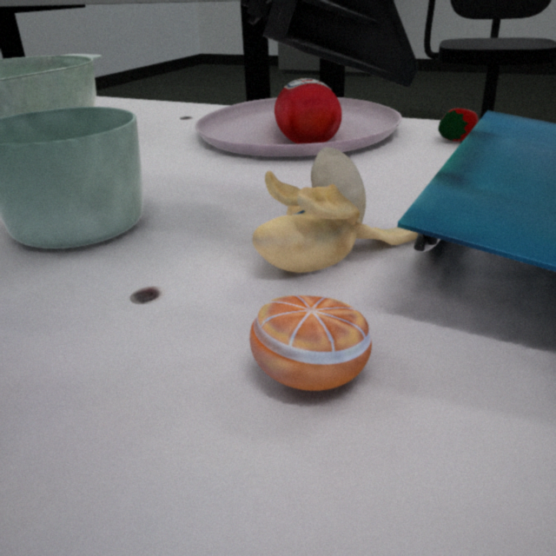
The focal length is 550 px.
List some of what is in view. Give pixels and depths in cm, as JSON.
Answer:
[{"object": "peeled banana", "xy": [308, 238], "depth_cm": 36.5}, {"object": "halved orange", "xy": [299, 327], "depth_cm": 25.5}, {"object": "pale green cup", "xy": [58, 186], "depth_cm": 39.8}]

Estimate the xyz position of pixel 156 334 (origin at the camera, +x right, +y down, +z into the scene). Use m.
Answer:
(-0.072, 0.034, 0.324)

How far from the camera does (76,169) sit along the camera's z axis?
397mm

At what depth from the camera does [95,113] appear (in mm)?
488

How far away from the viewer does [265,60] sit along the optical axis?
6.250 feet

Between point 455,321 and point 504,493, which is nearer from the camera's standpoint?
point 504,493

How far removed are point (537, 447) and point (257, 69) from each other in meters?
1.830

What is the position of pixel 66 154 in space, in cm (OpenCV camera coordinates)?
(-15.0, -8.8, 38.9)

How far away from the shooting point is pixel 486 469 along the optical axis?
0.227 metres

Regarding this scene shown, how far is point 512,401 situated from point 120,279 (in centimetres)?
26.3

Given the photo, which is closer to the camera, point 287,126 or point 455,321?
point 455,321

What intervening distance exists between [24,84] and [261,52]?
1392 mm

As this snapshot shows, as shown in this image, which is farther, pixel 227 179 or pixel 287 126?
pixel 287 126

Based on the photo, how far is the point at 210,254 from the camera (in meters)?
0.415

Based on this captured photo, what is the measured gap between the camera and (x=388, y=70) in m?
0.300

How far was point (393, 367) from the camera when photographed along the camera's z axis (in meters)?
0.289

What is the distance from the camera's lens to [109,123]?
1.598ft

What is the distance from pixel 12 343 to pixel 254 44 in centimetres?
173.1
